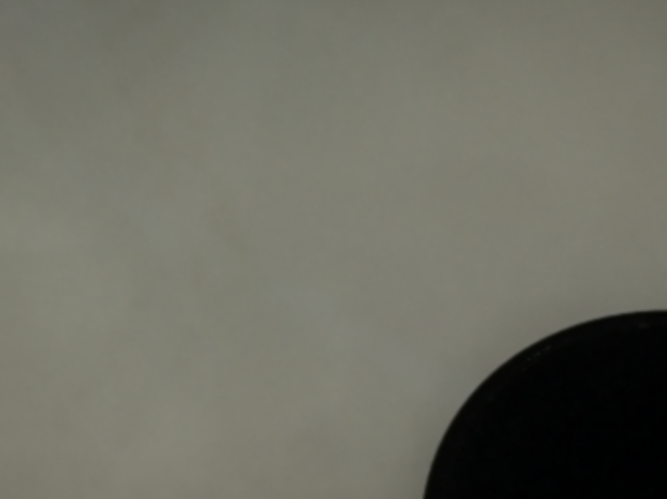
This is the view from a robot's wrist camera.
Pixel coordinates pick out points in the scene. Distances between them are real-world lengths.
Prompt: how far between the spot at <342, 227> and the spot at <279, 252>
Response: 14 mm

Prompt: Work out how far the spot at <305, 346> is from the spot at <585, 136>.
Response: 80 mm

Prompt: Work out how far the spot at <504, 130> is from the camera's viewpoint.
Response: 328 mm

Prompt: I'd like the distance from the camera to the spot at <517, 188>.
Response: 319 mm

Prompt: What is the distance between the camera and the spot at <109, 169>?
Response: 318 mm

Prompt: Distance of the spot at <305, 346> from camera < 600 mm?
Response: yep

